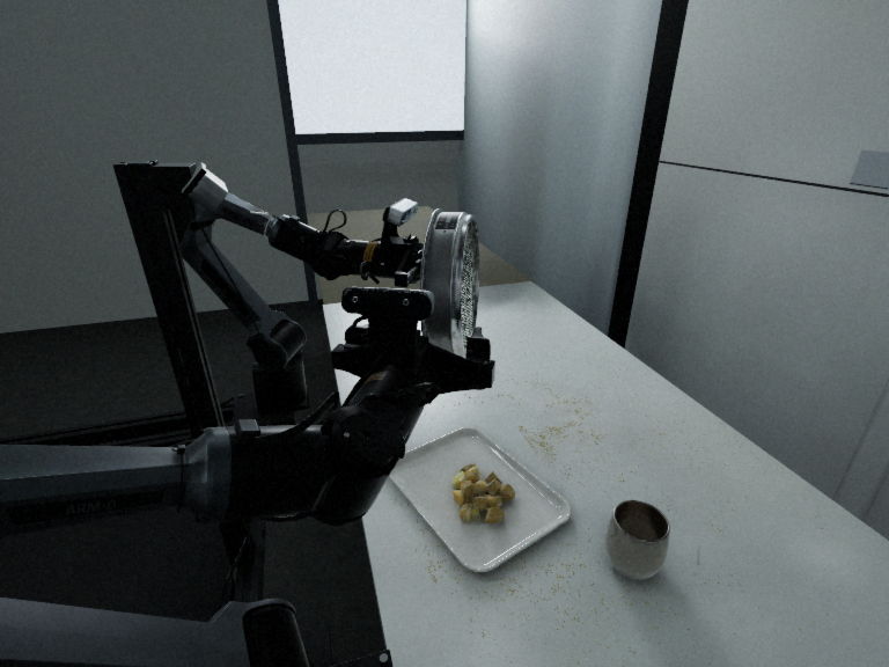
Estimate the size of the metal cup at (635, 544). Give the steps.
True size ≈ 9.3 cm
Opposite edges: (625, 575), (649, 503)
Apparent size = √((649 - 625)² + (575 - 503)²) = 76 px
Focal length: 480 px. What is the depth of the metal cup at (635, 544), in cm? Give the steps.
Depth = focal length · true size / apparent size = 480 · 9.3 / 76 = 58.7 cm
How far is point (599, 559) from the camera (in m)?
0.64
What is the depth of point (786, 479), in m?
0.77
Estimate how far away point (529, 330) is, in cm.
127.6
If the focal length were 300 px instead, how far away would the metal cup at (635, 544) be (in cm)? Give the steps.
Depth = focal length · true size / apparent size = 300 · 9.3 / 76 = 36.7 cm
